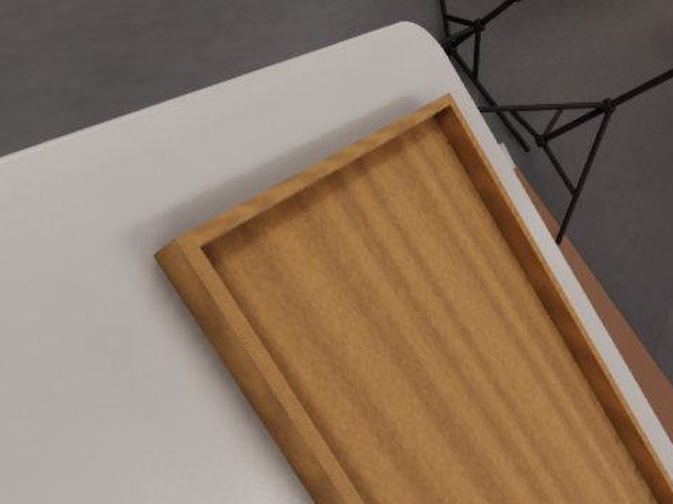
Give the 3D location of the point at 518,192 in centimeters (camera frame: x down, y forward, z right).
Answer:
(-5.1, 48.1, 15.9)

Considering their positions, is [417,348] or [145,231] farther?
[417,348]

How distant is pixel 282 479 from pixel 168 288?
4.11 inches

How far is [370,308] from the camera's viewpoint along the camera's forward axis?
0.317 metres

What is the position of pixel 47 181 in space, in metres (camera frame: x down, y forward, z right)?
(-0.030, 0.234, -0.123)

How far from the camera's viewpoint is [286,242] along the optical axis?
0.294 metres

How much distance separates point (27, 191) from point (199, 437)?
0.127 m

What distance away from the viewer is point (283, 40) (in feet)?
5.009

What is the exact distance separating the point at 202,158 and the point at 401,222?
13.6 centimetres

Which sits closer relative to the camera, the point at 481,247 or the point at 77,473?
the point at 77,473

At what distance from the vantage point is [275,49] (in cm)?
149.5

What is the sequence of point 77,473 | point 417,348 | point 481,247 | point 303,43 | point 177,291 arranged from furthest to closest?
point 303,43 > point 481,247 > point 417,348 > point 177,291 > point 77,473

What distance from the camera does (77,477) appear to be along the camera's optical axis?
0.679 feet

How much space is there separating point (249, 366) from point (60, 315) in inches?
3.16

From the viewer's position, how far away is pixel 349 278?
314 millimetres

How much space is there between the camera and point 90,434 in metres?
0.214

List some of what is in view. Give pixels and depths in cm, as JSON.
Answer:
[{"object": "wooden tray", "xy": [261, 383], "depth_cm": 24.6}]

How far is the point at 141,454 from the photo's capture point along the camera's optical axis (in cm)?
22.4
